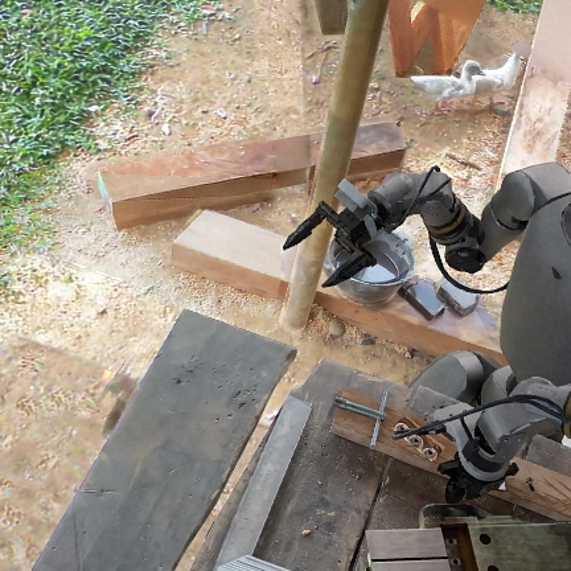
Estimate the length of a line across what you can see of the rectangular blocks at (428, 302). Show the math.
Physical span ~ 10.0 cm
Edge pixels: (410, 287), (438, 311)
Apparent span = sqrt((438 - 410)**2 + (311 - 287)**2) = 37 px
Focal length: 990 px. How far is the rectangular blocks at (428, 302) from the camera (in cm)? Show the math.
Depth = focal length * physical span / apparent span = 990 * 10.0 / 37 = 267.6 cm
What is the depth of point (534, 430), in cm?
116.5
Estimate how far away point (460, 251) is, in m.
1.519
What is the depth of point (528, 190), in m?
1.348
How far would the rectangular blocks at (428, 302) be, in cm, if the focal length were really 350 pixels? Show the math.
Depth = focal length * physical span / apparent span = 350 * 10.0 / 37 = 94.6 cm
